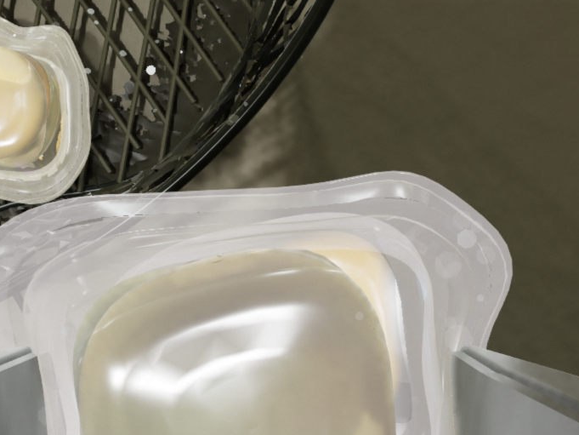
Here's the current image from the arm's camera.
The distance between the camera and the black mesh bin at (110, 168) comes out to 264mm.
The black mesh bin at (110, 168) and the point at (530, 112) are 100mm apart.
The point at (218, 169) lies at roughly 271mm from the camera.
